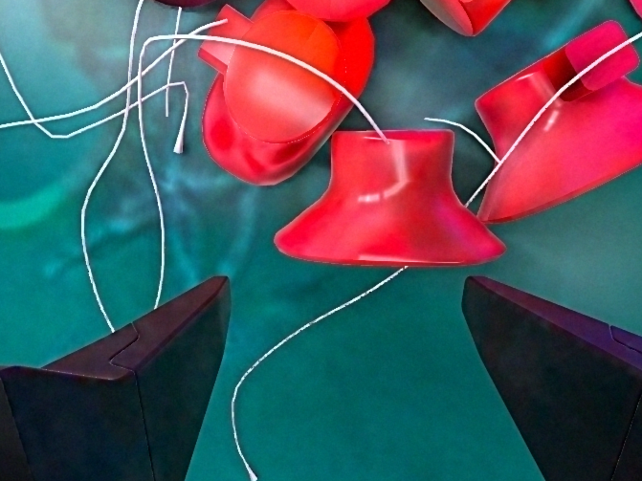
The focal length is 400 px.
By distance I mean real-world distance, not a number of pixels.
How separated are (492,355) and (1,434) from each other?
9.3 centimetres

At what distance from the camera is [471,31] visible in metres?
0.140

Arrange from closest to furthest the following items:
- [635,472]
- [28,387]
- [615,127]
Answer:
[28,387], [635,472], [615,127]

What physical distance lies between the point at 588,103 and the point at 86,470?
0.517 ft

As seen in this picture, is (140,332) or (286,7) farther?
(286,7)

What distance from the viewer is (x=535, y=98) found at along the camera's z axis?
0.136 meters

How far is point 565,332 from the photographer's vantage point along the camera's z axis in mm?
76

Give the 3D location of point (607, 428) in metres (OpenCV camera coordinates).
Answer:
(0.044, 0.029, 0.069)

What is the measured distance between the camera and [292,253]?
0.455 feet

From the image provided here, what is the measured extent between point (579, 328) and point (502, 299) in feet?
0.056

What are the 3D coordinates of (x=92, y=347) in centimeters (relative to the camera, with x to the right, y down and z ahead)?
(-3.8, 1.8, 6.4)

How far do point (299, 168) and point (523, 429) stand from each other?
0.392 feet

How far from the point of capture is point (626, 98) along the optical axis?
0.438 ft

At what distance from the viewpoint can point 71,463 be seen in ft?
0.147

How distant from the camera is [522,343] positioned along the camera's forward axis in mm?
87

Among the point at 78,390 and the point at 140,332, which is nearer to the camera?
the point at 78,390

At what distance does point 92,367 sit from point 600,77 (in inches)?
5.87

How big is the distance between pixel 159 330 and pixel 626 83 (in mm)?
158

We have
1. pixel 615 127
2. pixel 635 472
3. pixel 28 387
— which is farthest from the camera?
pixel 615 127

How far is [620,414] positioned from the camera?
66 mm

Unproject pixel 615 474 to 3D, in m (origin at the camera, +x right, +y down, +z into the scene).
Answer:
(0.044, 0.036, 0.068)

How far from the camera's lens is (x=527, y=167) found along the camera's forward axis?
139 mm

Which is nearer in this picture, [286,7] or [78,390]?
[78,390]
